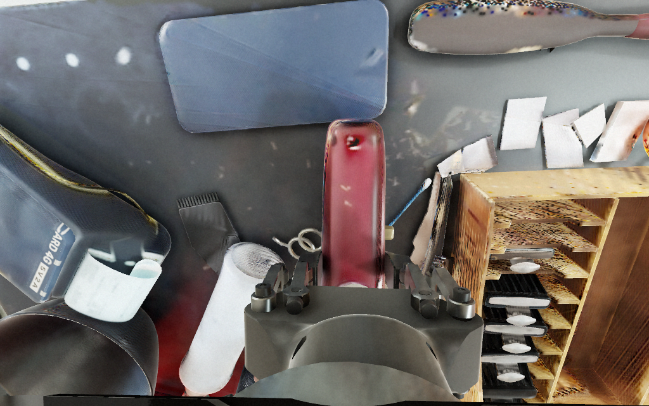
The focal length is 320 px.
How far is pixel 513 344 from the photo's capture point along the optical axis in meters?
0.241

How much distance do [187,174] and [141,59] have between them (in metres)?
0.093

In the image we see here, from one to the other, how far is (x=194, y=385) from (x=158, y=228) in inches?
6.20

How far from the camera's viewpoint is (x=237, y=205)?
0.283 metres

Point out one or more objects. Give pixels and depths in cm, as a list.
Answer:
- dark blue phone [237,58]: 22.5 cm
- maroon hair clipper [342,257]: 20.9 cm
- small white packet [630,129]: 23.3 cm

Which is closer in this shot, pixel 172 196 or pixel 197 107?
pixel 197 107

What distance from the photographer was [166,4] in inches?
8.74

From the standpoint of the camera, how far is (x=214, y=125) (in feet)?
0.804

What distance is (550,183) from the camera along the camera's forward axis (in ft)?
0.749

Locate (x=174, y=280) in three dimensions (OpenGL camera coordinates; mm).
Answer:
(-153, -78, -321)

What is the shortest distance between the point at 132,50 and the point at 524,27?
0.274 metres

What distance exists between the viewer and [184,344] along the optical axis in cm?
35.8

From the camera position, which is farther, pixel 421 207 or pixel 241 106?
pixel 421 207

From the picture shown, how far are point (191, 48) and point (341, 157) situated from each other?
137mm

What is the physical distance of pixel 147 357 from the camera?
0.282 m

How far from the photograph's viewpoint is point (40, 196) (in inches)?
9.07

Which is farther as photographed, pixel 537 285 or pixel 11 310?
pixel 11 310

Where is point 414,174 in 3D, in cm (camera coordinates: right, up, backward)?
(7.5, 2.4, -26.2)
